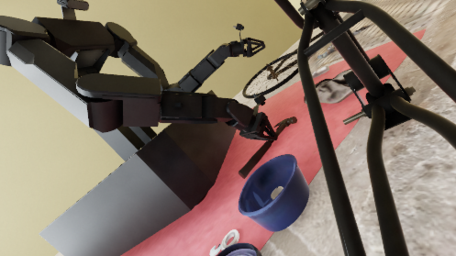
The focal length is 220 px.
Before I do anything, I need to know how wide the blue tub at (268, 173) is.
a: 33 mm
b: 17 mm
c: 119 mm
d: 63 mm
c
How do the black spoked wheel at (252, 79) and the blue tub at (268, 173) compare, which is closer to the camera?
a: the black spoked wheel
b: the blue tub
b
